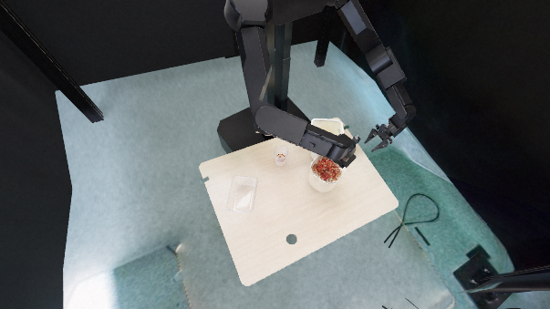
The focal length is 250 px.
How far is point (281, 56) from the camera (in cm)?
120.8
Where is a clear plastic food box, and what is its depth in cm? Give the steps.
Pixel: (240, 199)
Opposite edges: (239, 212), (245, 176)
Size in the image = √((245 - 239)² + (212 - 176)²) = 36 px
Real size ≈ 16.2 cm
Distance = focal length · real size / size in the image = 250 · 16.2 / 36 = 112.5 cm
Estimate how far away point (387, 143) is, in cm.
113.4
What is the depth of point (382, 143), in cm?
113.0
